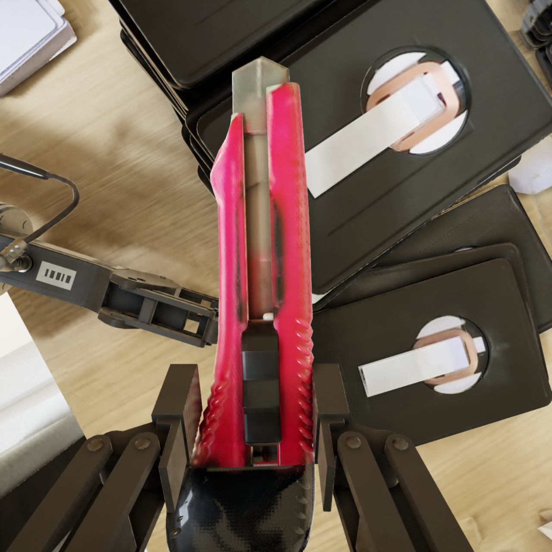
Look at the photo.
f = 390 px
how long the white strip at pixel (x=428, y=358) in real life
6.9 cm
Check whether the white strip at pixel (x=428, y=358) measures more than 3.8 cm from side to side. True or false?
false
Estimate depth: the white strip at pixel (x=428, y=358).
25.3 cm
